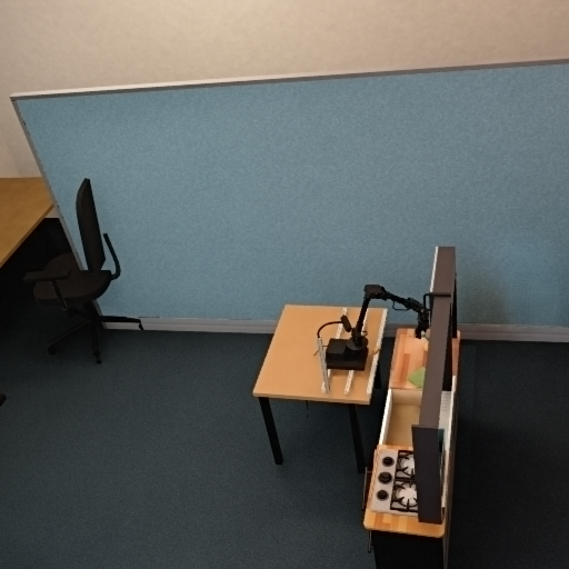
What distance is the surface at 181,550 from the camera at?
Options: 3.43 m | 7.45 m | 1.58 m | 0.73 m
3.43 m
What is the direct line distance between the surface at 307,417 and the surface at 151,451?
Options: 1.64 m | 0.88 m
0.88 m
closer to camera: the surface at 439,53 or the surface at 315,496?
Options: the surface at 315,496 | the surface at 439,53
the surface at 315,496
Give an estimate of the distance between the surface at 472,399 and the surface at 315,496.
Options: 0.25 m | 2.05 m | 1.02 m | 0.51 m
1.02 m
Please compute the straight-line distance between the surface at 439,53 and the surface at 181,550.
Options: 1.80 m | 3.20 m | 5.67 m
3.20 m
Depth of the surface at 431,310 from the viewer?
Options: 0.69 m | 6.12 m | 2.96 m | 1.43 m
2.96 m
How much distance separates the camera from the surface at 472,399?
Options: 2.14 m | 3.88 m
3.88 m
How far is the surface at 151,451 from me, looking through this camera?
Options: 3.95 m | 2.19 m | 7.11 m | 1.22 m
3.95 m
